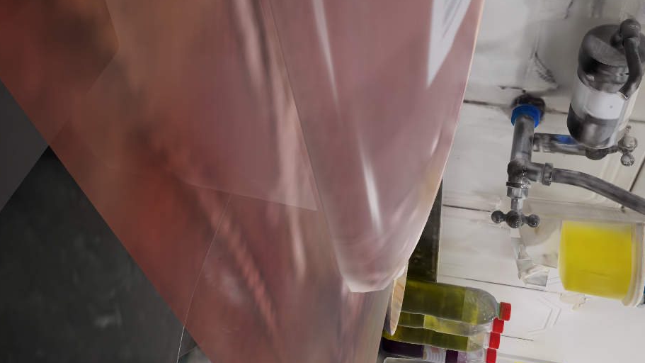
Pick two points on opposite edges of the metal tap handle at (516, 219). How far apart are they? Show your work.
Actual size ~ 5.5 cm
Edges: (491, 217), (540, 221)
Size in the image = sqrt((540 - 491)**2 + (221 - 217)**2) = 49 px
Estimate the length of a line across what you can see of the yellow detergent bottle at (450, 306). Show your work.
Actual size ~ 6.0 cm
Edges: (448, 319), (454, 284)
Size in the image = sqrt((454 - 448)**2 + (319 - 284)**2) = 36 px
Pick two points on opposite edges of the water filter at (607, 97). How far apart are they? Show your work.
Actual size ~ 6.7 cm
Edges: (574, 80), (632, 110)
Size in the image = sqrt((632 - 574)**2 + (110 - 80)**2) = 65 px
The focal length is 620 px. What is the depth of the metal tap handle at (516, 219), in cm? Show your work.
Depth = focal length * actual size / size in the image = 620 * 5.5 / 49 = 69.6 cm
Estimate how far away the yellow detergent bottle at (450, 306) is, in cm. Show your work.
Depth = focal length * actual size / size in the image = 620 * 6.0 / 36 = 103.3 cm
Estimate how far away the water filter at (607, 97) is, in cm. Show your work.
Depth = focal length * actual size / size in the image = 620 * 6.7 / 65 = 63.9 cm
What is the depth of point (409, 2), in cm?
8.9
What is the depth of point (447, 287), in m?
1.08
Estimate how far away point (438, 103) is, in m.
0.12
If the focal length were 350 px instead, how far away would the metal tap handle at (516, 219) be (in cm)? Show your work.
Depth = focal length * actual size / size in the image = 350 * 5.5 / 49 = 39.3 cm
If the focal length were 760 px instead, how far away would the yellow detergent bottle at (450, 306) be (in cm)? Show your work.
Depth = focal length * actual size / size in the image = 760 * 6.0 / 36 = 126.7 cm
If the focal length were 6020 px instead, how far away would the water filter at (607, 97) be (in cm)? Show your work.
Depth = focal length * actual size / size in the image = 6020 * 6.7 / 65 = 620.5 cm
